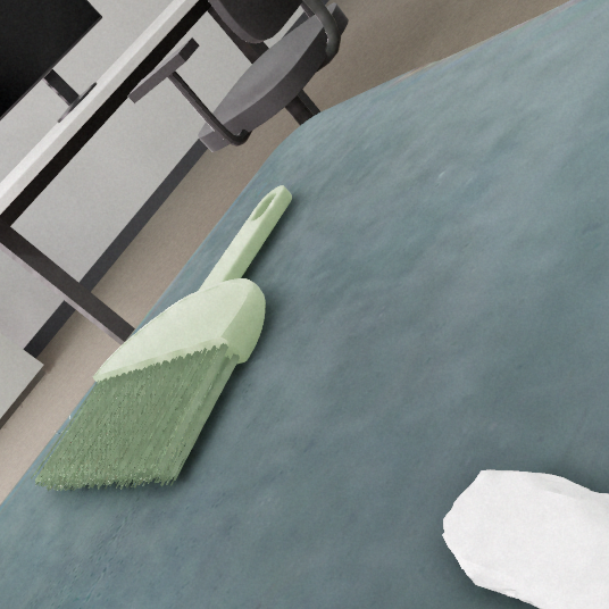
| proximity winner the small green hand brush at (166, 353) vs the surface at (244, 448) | surface at (244, 448) |
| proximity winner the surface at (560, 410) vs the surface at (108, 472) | surface at (560, 410) |
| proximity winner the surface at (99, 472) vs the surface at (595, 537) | surface at (595, 537) |
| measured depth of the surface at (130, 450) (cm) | 29.8 |
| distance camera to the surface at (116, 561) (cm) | 27.1 |
